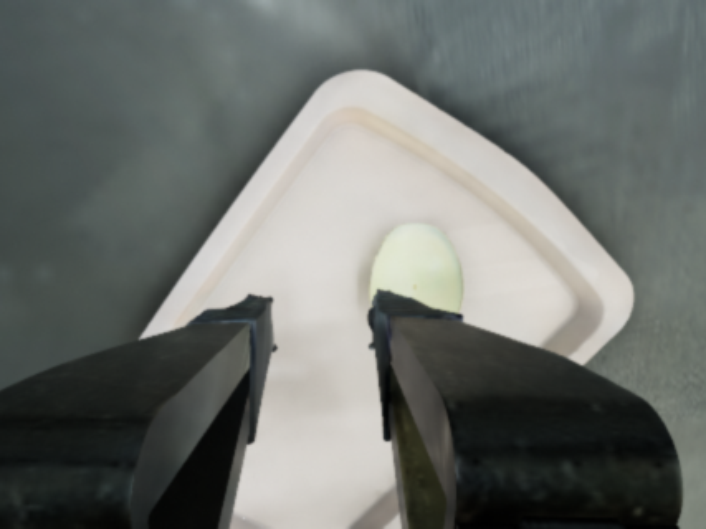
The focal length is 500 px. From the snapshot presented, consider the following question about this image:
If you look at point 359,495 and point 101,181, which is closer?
point 101,181

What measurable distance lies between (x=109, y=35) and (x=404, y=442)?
0.537ft

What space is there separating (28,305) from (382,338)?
17.9 centimetres

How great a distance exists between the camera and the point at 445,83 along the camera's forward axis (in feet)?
0.574

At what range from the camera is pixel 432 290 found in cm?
19.5

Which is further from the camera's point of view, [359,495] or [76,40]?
[359,495]

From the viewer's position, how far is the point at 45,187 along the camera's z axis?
0.624ft

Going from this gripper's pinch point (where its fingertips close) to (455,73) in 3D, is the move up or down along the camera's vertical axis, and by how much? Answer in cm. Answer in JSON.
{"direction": "up", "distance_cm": 7.8}

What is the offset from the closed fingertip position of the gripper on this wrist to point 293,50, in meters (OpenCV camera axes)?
(-0.013, -0.085, 0.043)

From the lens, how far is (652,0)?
0.165 metres

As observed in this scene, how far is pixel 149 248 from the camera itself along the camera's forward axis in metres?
0.200

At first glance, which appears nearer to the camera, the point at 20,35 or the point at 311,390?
the point at 20,35

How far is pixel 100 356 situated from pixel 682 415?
252 millimetres

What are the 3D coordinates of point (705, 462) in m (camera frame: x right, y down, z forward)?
(0.169, 0.095, 0.240)

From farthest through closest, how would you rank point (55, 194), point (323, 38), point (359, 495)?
point (359, 495), point (55, 194), point (323, 38)

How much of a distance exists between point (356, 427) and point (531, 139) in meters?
0.145

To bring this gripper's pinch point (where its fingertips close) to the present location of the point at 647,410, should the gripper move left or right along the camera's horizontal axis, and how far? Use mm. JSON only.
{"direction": "right", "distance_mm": 36}

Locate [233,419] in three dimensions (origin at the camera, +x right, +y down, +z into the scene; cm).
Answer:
(-2.3, 2.9, 9.5)

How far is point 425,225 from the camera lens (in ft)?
0.626

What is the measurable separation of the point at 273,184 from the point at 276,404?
10.4 centimetres

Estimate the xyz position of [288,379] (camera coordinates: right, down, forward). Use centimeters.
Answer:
(-2.9, 5.1, 22.1)

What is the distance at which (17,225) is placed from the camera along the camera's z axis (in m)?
0.196

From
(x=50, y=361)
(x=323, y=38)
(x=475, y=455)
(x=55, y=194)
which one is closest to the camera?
(x=475, y=455)

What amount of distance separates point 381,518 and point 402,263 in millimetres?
134

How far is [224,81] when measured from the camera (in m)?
0.175

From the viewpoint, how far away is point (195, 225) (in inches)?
7.70

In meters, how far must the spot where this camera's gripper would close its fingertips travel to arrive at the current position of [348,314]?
0.081
